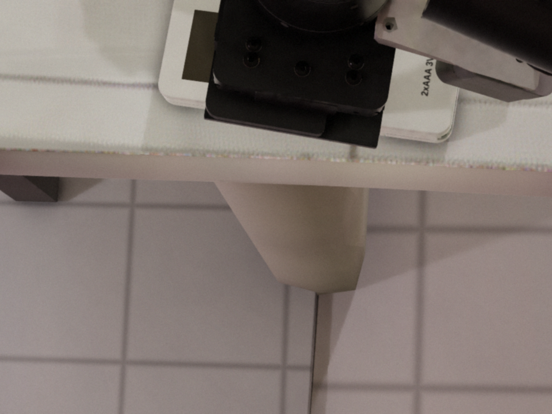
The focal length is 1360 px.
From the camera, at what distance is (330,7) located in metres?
0.460

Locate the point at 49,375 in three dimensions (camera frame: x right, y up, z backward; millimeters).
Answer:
(-297, -221, -1782)

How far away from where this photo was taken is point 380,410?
5.816ft

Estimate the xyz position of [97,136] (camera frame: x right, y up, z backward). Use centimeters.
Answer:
(-8.5, 3.3, -64.8)

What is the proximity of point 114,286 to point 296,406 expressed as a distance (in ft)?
0.941

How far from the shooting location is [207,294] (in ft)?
5.854

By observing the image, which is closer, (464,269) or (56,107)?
(56,107)

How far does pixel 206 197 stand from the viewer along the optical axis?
71.18 inches

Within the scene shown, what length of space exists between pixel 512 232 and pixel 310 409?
35.4cm

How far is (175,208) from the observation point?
71.21 inches

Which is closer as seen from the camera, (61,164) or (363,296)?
(61,164)

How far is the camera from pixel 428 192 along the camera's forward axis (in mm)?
1820

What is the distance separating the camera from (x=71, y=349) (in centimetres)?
178.6

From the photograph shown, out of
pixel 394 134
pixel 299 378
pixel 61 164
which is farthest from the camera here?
pixel 299 378

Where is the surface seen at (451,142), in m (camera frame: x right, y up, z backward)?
(0.081, 0.030, -0.633)

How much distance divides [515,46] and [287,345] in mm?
1368

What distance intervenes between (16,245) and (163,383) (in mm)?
272

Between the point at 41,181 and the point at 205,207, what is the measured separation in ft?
0.726

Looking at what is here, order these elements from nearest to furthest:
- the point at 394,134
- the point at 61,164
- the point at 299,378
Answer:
the point at 394,134
the point at 61,164
the point at 299,378

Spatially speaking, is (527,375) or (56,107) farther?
(527,375)

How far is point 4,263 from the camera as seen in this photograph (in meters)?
1.815

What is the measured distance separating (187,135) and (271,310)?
1.142 m

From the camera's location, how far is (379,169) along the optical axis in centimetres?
64.8
